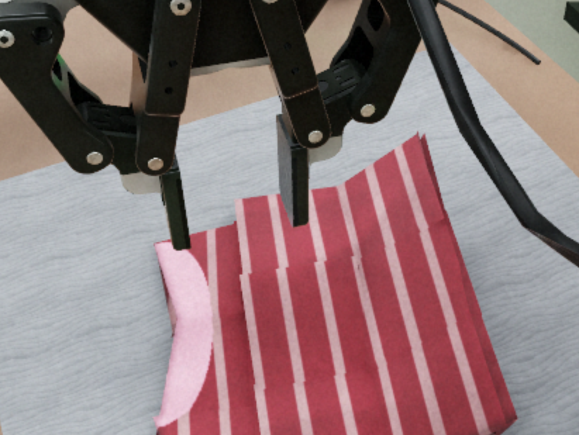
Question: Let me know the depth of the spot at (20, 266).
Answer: 662 mm.

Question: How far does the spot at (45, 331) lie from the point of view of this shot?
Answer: 618 mm.

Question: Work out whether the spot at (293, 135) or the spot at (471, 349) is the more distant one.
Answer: The spot at (471, 349).

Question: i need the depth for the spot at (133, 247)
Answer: 669 mm.

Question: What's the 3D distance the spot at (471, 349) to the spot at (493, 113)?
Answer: 297 mm.

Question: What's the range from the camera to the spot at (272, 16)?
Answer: 250 mm.

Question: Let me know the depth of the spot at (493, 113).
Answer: 749 mm.

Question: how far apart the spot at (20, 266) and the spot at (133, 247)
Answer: 85 mm.

